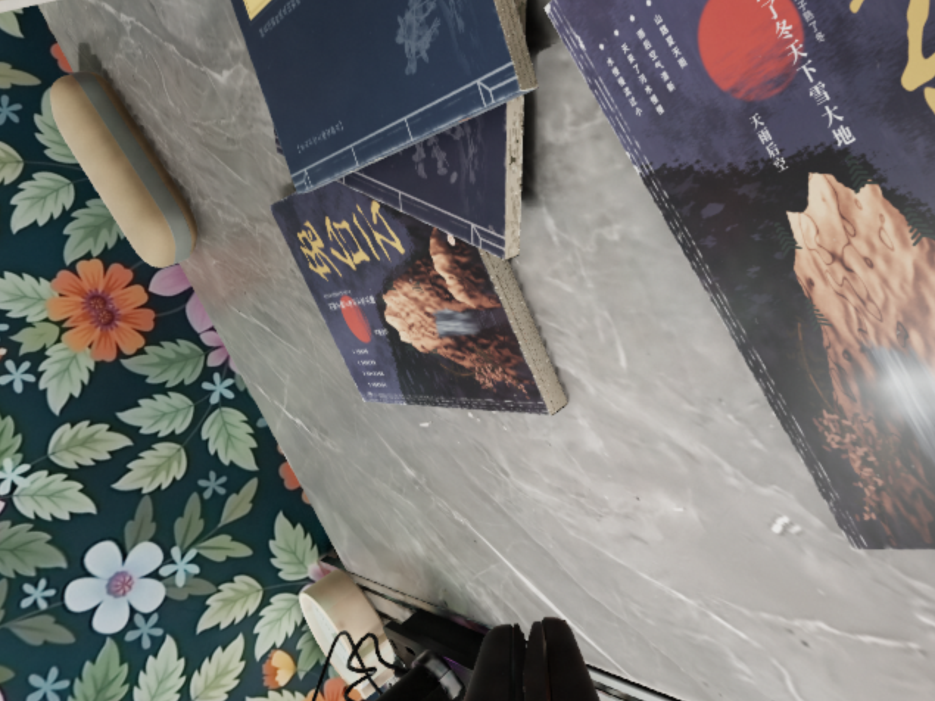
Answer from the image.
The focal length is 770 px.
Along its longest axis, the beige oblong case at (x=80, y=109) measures 17.7 centimeters.
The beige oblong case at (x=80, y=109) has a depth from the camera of 63.9 centimeters.
